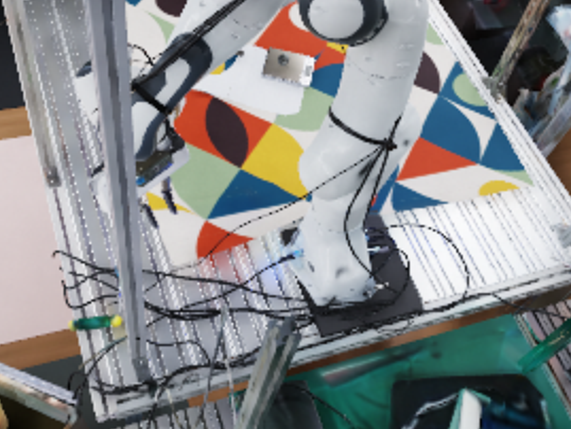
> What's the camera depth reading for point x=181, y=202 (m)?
around 1.41 meters
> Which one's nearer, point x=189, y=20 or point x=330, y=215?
point x=189, y=20
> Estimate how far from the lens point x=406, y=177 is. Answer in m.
around 1.55 meters
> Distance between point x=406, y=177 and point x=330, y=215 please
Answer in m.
around 0.40 meters
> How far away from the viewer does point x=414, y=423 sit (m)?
around 1.24 meters
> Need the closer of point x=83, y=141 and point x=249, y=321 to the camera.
point x=249, y=321
